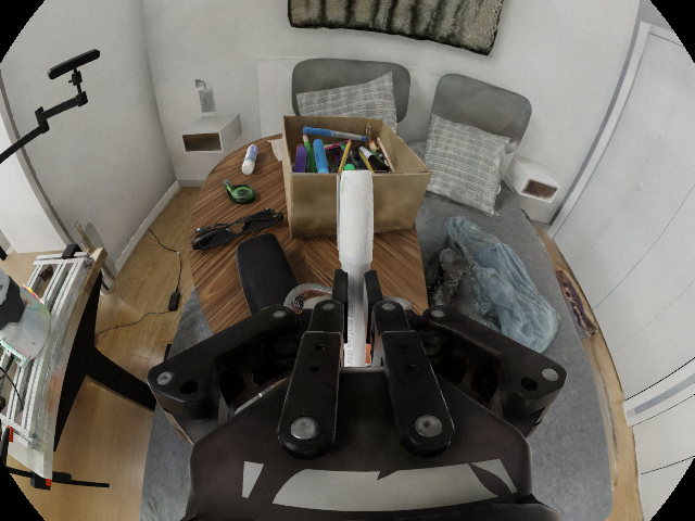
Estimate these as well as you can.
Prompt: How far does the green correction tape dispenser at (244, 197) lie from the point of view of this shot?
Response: 42.8 cm or so.

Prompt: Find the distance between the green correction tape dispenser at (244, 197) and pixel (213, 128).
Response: About 134.5 cm.

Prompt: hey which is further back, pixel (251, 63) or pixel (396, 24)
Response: The farther one is pixel (251, 63).

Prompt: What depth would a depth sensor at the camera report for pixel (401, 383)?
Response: Roughly 6.1 cm.

